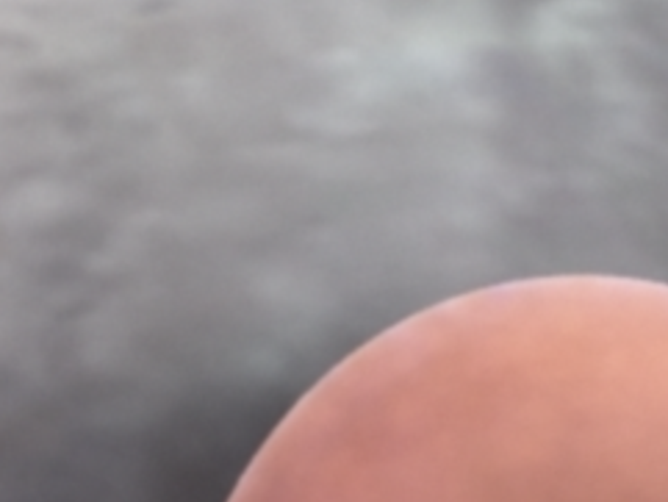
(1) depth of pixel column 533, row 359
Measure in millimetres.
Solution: That's 106 millimetres.
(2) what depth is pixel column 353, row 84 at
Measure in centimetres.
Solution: 16.7 centimetres, roughly.
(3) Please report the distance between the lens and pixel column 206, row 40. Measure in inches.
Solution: I'd say 6.7 inches.
